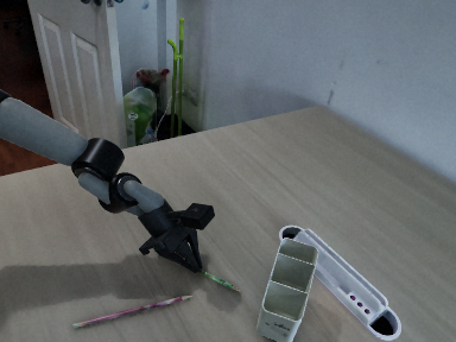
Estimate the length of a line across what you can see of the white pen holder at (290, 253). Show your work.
Actual size ≈ 6.4 cm
Edges: (267, 285), (307, 297)
Apparent size = √((307 - 267)² + (297 - 285)²) = 42 px
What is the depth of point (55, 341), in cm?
49.7
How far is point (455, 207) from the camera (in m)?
0.919
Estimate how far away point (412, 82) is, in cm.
106.5
